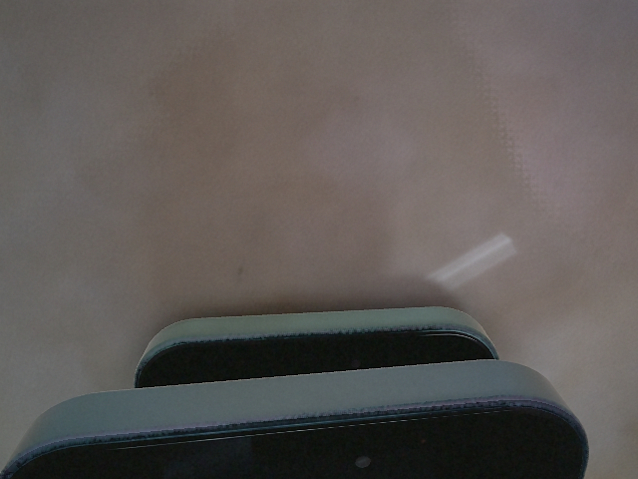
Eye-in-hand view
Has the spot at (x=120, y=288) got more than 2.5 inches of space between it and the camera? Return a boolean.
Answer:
True
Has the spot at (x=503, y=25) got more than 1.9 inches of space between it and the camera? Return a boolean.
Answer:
True
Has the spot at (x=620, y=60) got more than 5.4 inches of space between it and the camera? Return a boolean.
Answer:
False
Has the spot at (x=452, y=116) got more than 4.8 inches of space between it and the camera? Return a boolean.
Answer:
False
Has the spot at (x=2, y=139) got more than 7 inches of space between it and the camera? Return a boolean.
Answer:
False
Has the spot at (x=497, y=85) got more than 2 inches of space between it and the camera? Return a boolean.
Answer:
True
